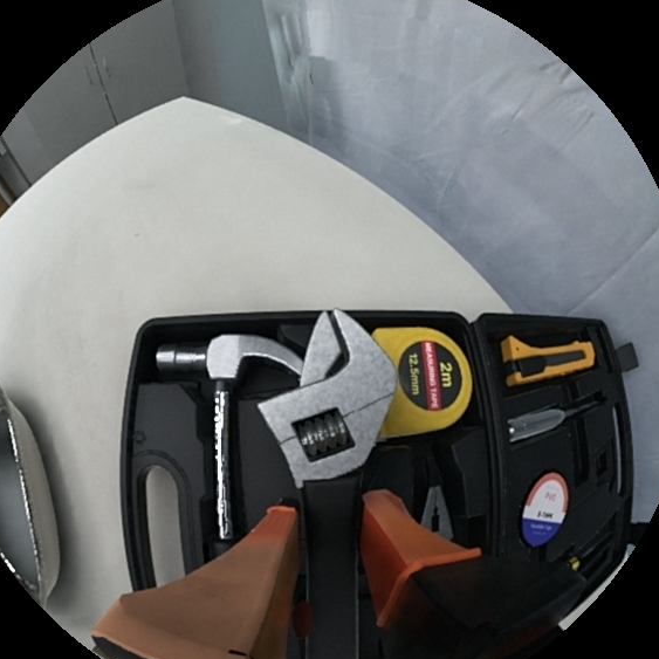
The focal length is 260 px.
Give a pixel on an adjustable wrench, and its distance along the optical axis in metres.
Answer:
(335,432), 0.077 metres

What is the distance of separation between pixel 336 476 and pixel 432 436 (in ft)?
0.30

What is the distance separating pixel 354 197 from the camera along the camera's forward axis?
23.7 cm

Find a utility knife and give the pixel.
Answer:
(517, 355)

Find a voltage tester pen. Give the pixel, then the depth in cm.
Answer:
(524,423), 12.6 cm

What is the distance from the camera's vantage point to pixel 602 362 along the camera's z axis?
0.15 m

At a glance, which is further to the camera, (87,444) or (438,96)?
(438,96)

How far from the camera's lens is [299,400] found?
0.253ft

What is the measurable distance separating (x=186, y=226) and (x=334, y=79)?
33.2 centimetres

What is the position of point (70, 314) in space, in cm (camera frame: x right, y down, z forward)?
(-24.1, -2.0, 15.7)

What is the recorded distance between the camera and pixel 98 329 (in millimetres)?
154

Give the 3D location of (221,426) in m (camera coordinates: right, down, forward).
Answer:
(-0.054, 0.049, 0.117)

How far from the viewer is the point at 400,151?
0.955ft

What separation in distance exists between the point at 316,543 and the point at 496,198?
1.060 ft

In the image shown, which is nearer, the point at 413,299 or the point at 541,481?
the point at 541,481

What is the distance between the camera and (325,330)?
0.09m

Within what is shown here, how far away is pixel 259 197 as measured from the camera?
0.23 m

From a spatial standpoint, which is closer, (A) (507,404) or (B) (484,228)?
(A) (507,404)

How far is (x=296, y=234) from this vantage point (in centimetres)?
20.6

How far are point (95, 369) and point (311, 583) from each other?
200 mm
